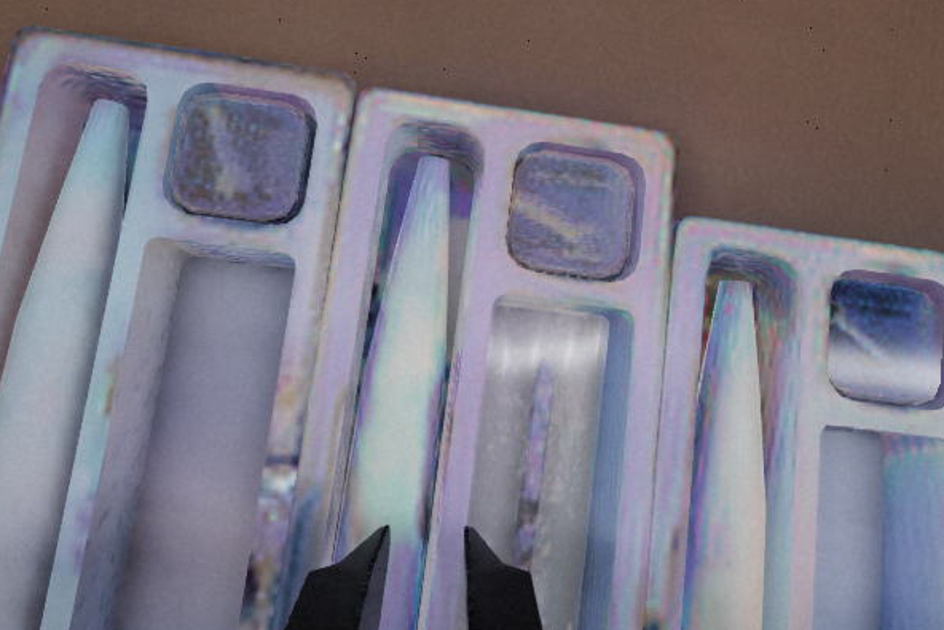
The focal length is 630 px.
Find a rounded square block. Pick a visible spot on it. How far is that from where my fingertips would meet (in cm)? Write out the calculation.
Where the fingertips would meet: pixel (427, 535), depth ≈ 16.3 cm
Rounded square block: pixel (865, 348), depth ≈ 20.6 cm
Ahead = object depth − fingertip depth = 20.6 − 16.3 = 4.3 cm
Right of the fingertips ≈ 14.2 cm
Down from the fingertips ≈ -4.3 cm
Distance = √(ahead² + right² + down²) = √(4.3² + 14.2² + (-4.3)²) = 15.4 cm
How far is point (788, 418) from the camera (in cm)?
20.3
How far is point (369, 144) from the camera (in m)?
0.200
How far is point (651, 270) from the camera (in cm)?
20.1
